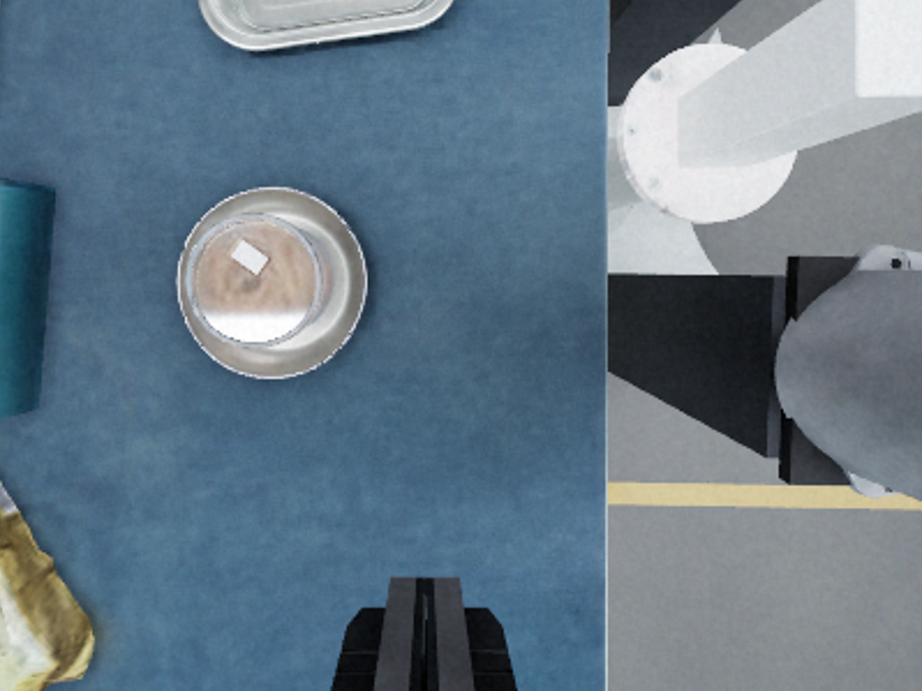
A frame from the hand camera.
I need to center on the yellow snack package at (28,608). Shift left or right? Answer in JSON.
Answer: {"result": "left"}
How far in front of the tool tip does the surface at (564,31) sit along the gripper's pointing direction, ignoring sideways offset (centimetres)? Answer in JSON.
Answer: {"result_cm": 29.2}
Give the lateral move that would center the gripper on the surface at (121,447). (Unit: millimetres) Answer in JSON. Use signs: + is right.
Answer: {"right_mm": -230}
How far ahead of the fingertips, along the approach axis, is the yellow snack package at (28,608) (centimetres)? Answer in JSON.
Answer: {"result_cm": 24.7}
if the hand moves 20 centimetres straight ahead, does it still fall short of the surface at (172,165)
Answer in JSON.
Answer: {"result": true}
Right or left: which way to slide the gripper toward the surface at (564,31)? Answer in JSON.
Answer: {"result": "right"}
